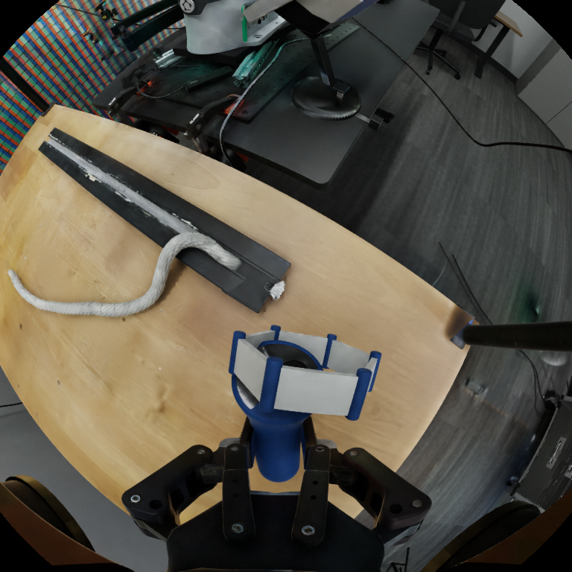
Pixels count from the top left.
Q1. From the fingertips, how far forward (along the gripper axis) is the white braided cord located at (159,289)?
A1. about 12.2 cm

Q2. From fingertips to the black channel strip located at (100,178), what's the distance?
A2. about 44.9 cm

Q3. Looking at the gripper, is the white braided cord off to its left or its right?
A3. left

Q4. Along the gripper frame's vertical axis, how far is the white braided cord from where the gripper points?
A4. 9.0 cm up

